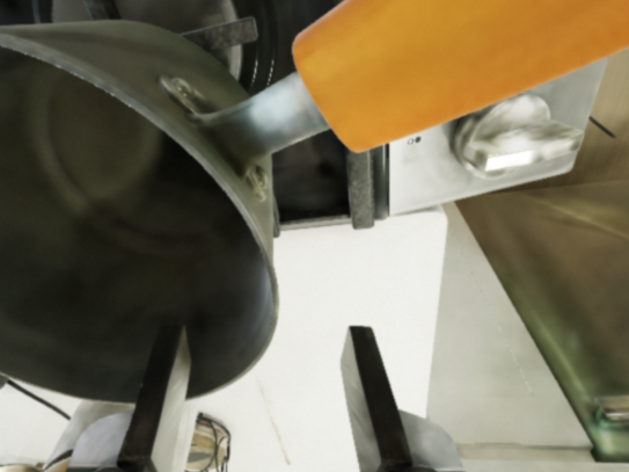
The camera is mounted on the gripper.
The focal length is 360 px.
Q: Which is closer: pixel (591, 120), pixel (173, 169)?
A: Pixel (173, 169), by the look of it.
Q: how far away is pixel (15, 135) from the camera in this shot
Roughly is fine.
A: I'd estimate 7 inches.
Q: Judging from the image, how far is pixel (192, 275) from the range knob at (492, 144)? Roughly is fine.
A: Approximately 8 inches.
